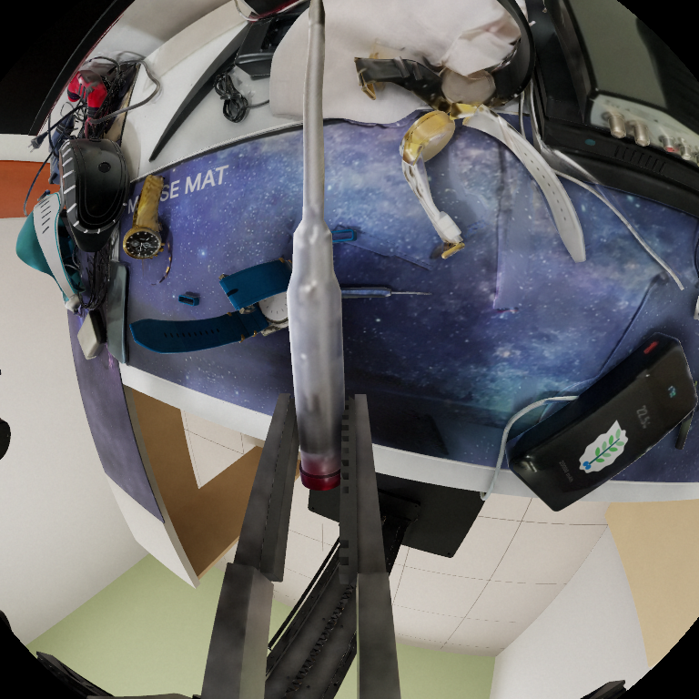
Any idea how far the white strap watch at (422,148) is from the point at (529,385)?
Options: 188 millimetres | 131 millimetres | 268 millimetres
188 millimetres
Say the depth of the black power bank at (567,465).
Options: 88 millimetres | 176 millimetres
176 millimetres
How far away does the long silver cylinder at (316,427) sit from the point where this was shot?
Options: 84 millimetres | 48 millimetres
84 millimetres
